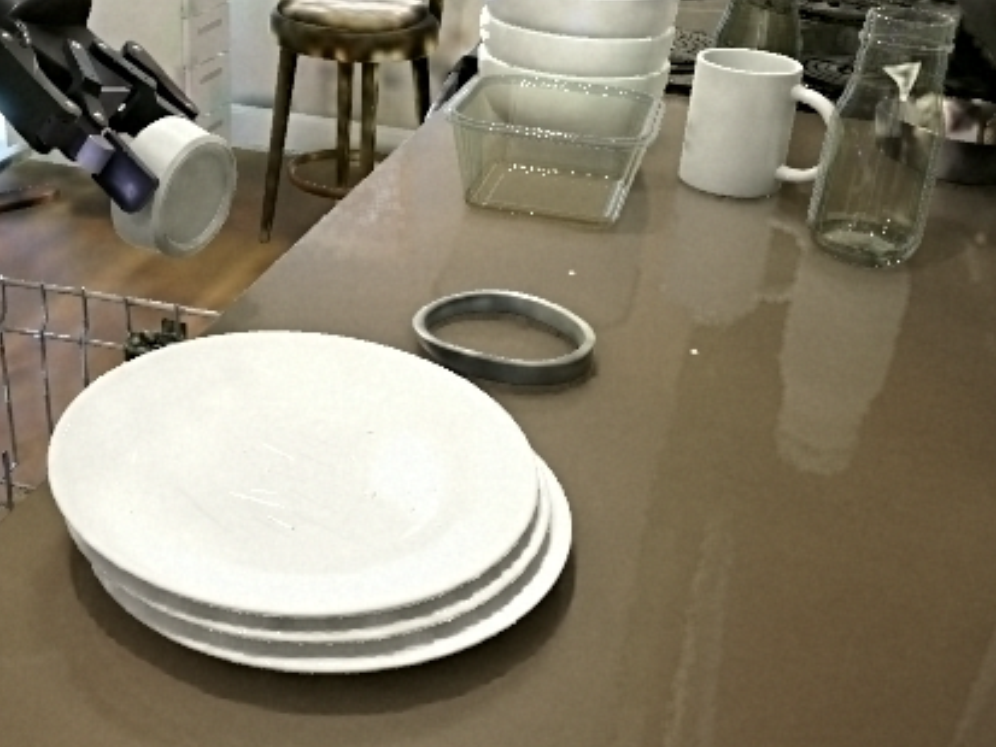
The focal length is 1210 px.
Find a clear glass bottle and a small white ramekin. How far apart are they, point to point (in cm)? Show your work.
Clear glass bottle: pixel (898, 157), depth ≈ 78.9 cm
Small white ramekin: pixel (179, 201), depth ≈ 63.0 cm
Offset across the image ≈ 43.5 cm
Depth offset = 78.9 − 63.0 = 15.9 cm
Straight-line distance = √(offset across the image² + depth offset²) = √(43.5² + 15.9²) = 46.3 cm
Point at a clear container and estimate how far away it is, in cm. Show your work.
Position in the image: (563, 157)
Opposite edges: (453, 136), (641, 162)
Apparent span = √((641 − 453)² + (162 − 136)²) = 190 px
Actual span ≈ 13.1 cm
Depth = focal length × actual span ÷ apparent span = 1210 × 13.1 ÷ 190 = 83.4 cm
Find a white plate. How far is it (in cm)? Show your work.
Position in the image: (307, 454)
Opposite edges: (48, 475), (537, 475)
Apparent span = 537 − 48 = 489 px
Actual span ≈ 19.6 cm
Depth = focal length × actual span ÷ apparent span = 1210 × 19.6 ÷ 489 = 48.5 cm
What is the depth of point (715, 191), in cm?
94.4
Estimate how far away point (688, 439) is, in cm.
60.9
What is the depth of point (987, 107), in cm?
110.4
